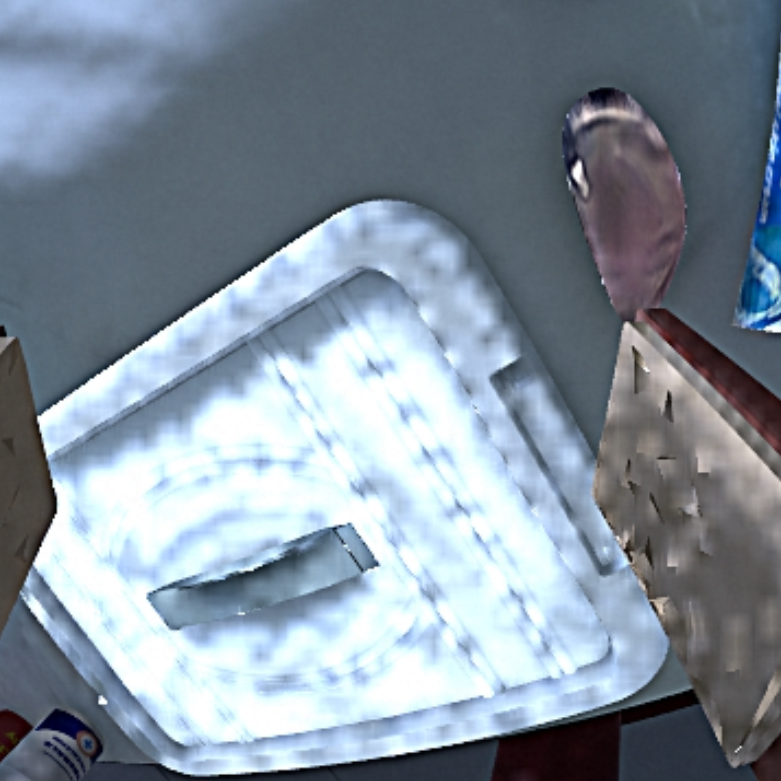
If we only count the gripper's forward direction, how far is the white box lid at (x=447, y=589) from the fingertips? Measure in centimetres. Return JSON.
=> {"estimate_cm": 13.0}
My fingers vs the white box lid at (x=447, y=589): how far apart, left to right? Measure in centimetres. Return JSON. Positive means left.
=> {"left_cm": -5.3}
